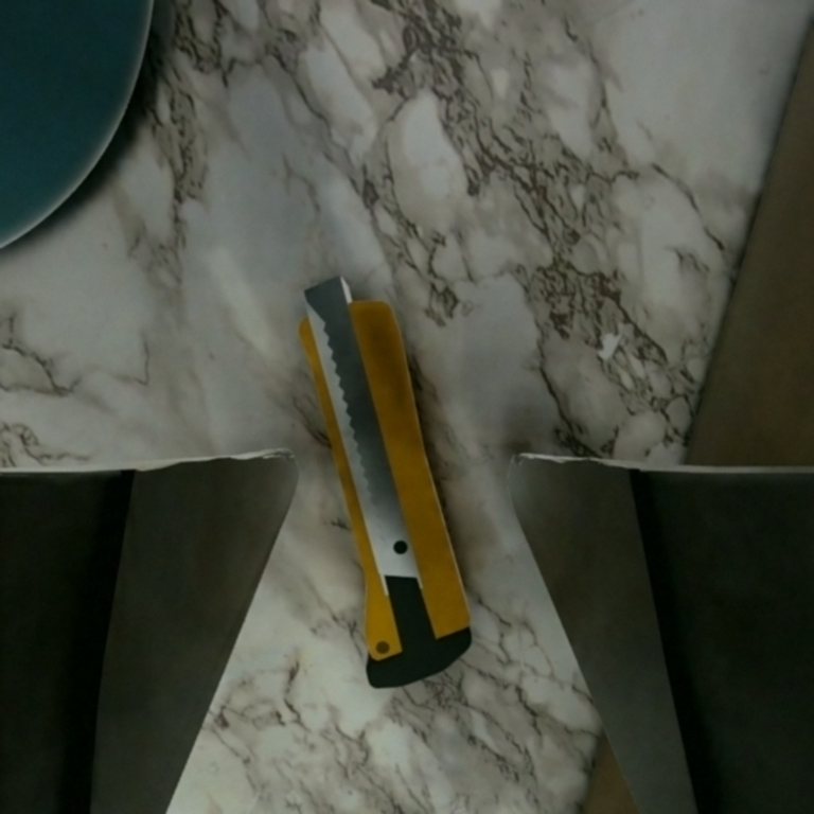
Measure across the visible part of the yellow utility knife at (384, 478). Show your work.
True size ≈ 12.9 cm
Edge pixels: (346, 285), (424, 678)
Size in the image = √((424 - 346)² + (678 - 285)²) = 401 px
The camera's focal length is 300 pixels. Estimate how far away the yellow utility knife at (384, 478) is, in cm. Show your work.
Distance = focal length · true size / size in the image = 300 · 12.9 / 401 = 9.7 cm
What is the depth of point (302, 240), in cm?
9.8
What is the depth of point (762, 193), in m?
0.10
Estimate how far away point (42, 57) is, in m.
0.07
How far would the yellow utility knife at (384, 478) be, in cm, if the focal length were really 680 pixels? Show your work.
Distance = focal length · true size / size in the image = 680 · 12.9 / 401 = 21.9 cm
